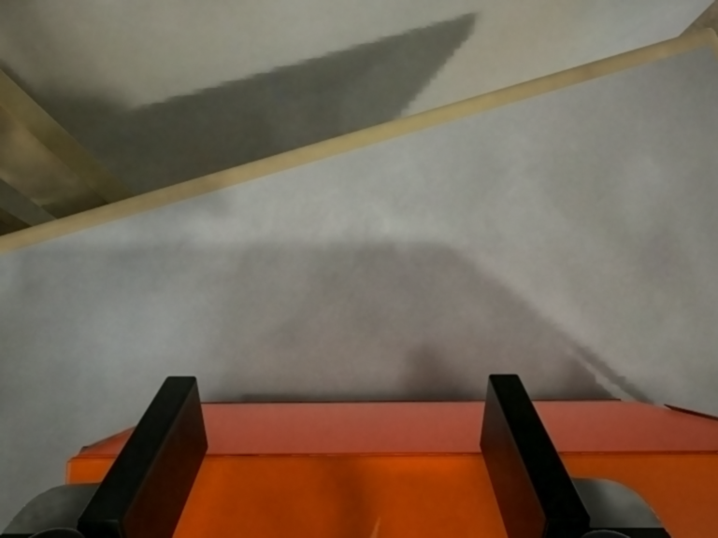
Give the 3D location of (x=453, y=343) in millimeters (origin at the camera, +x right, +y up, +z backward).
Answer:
(48, -38, -229)

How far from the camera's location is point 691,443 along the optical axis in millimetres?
131

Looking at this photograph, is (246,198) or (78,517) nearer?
(78,517)

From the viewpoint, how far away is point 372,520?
12.0 cm

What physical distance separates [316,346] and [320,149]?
0.104m

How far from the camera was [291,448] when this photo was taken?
0.128 m

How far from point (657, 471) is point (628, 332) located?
125 mm

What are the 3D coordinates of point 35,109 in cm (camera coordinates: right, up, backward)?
(-16.2, 8.0, -22.7)

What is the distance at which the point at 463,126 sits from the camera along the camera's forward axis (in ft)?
0.801

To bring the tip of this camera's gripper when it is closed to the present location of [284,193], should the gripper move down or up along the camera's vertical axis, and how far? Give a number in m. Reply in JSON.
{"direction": "up", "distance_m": 0.072}

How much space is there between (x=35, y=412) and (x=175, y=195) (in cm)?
12.8

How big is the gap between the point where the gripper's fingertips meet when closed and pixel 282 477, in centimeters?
2.9

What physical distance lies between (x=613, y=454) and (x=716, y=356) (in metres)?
0.154

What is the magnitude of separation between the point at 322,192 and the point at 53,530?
0.192 metres

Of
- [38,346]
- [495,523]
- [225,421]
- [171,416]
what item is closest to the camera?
[171,416]

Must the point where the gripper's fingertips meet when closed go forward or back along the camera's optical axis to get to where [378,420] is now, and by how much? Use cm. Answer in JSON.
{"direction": "forward", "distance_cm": 5.4}

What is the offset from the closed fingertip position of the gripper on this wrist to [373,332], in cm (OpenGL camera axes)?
(1.2, 0.1, -11.6)

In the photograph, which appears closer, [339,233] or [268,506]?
[268,506]

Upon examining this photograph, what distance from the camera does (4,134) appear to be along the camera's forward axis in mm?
214

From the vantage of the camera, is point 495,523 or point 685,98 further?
point 685,98

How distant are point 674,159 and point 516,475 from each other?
9.10 inches

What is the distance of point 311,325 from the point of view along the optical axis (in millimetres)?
230

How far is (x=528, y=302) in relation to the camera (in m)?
0.232

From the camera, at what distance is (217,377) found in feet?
0.745

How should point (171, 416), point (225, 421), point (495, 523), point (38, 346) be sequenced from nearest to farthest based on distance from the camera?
1. point (171, 416)
2. point (495, 523)
3. point (225, 421)
4. point (38, 346)

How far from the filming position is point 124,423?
224 millimetres

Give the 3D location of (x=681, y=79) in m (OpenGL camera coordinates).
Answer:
(0.176, 0.103, -0.247)
